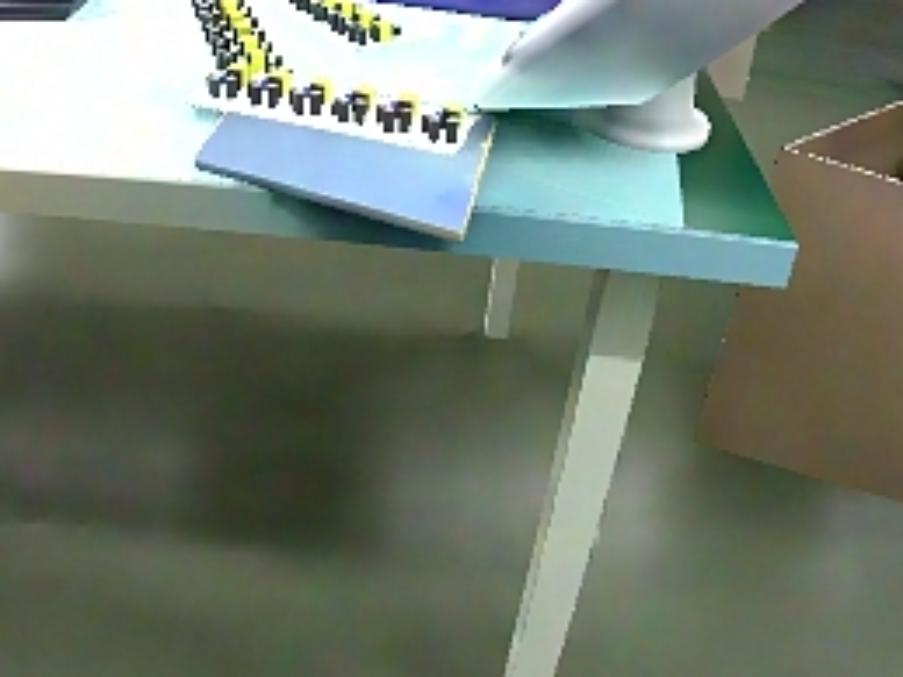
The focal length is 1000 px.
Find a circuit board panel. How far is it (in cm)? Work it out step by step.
Location: (259, 95)
Edges: (206, 80), (470, 132)
Size in pixels = sqrt((470 - 206)^2 + (132 - 80)^2) = 269 px
Physical size: about 17.5 cm
Distance from the camera = focal length * physical size / size in pixels = 1000 * 17.5 / 269 = 65.1 cm
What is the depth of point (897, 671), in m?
1.208
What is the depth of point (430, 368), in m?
1.651
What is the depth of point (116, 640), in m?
1.127
